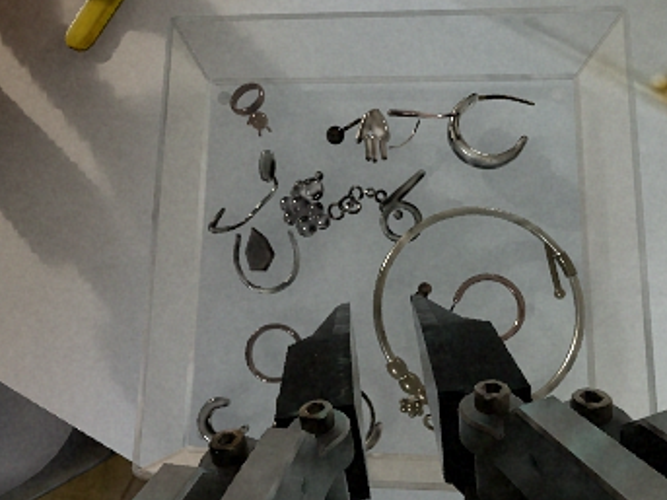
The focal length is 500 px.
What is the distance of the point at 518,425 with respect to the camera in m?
0.06

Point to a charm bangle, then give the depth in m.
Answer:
[413,388], 0.139 m

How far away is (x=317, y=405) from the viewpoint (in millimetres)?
75

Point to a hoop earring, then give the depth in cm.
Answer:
(452, 129), 15.4 cm

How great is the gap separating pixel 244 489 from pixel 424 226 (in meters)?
0.11

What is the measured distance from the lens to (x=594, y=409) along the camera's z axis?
0.06m

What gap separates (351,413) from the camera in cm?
8.1

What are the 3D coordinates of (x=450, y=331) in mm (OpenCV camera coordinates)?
(24, 17, 101)

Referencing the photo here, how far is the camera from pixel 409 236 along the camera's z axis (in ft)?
0.49

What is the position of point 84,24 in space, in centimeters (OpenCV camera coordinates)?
(-8.6, -7.8, 18.1)

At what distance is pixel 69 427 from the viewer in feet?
2.16

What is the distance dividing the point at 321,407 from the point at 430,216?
9.0 cm

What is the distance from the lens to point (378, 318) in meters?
0.14

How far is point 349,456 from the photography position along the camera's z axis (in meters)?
0.07
